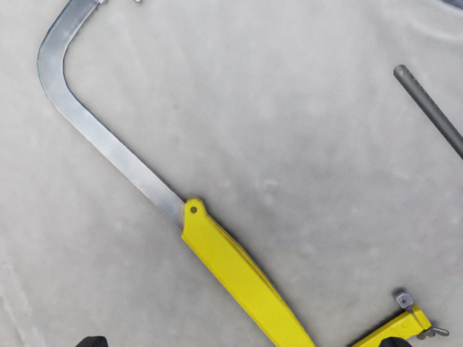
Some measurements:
Operator: Do I correct left or right to get aligned with pixel [433, 306]?
Robot: right
Operator: I need to line up with the grey saw blade. How far sideways? Use centimetres.
Robot: right 13.8
Operator: does pixel [22, 152] fall within 35 centimeters of gripper tips
True or false?
Robot: true
Operator: Under 10 centimeters from my fingertips to pixel [201, 258]? True or false?
Robot: false
